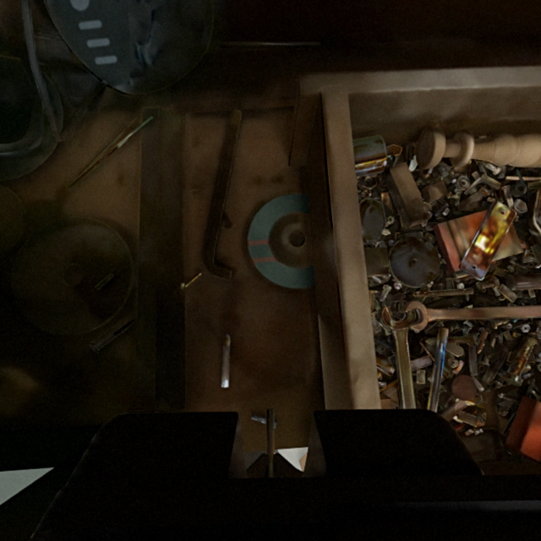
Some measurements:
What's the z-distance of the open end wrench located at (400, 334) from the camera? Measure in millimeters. Its depth is about 284 millimeters.
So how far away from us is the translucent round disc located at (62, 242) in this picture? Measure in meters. Approximately 0.333 meters.
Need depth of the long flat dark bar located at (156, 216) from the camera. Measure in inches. I'd estimate 13.4 inches.
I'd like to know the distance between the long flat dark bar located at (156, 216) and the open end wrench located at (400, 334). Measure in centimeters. About 25.9 centimeters apart.
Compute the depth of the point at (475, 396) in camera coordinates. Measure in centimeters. I'd say 28.6 centimeters.
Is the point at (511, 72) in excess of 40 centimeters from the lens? Nope
